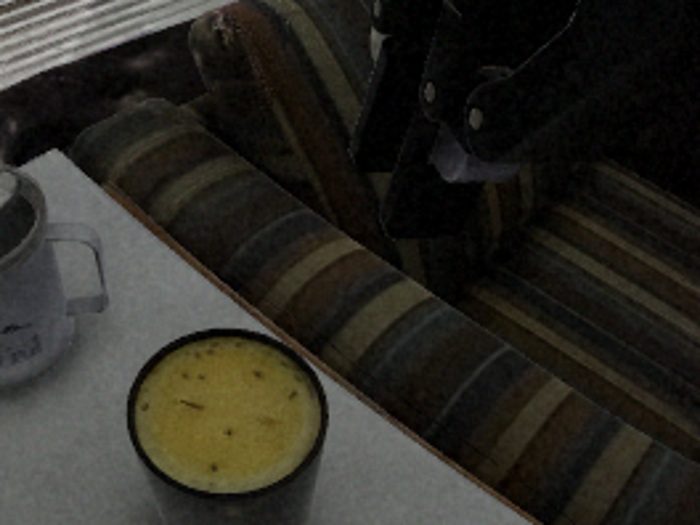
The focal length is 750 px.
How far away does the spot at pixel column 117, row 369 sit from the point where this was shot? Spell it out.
Four hundred forty-five millimetres.
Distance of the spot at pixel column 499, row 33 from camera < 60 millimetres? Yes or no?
No.
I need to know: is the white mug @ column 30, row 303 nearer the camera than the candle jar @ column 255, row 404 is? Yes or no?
No.
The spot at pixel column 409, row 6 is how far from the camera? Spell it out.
One hundred sixty-five millimetres.
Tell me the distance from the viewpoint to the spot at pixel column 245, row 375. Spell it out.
Three hundred forty-one millimetres.
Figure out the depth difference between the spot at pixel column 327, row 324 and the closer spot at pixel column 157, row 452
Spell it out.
Two hundred forty-seven millimetres.
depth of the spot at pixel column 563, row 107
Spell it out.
One hundred nine millimetres.
